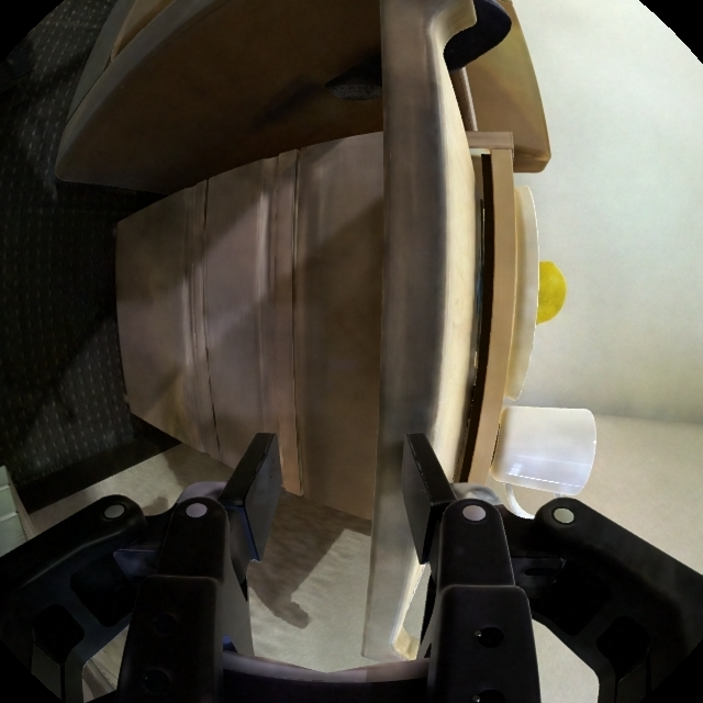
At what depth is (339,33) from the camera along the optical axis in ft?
0.528

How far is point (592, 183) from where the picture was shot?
663 mm

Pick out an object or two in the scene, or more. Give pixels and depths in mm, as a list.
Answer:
- white mug (528, 447): 248 mm

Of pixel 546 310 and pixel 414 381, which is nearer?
pixel 414 381

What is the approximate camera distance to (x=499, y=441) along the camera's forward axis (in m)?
0.268

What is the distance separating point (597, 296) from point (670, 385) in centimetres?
42.7

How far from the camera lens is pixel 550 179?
28.48 inches

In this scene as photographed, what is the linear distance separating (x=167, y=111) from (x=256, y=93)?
0.371 feet

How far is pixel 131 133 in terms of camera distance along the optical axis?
269mm

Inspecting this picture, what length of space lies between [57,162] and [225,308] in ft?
1.455

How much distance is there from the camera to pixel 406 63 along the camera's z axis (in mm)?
74

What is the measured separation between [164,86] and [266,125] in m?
0.154

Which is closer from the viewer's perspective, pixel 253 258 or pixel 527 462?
pixel 527 462

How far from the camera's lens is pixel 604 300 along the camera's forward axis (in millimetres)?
725

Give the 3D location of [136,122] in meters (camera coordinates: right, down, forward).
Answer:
(-0.266, -0.284, 0.248)

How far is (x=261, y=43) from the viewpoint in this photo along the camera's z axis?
0.166m

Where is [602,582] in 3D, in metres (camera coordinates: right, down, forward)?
(0.050, 0.046, 0.036)

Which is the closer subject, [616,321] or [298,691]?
[298,691]
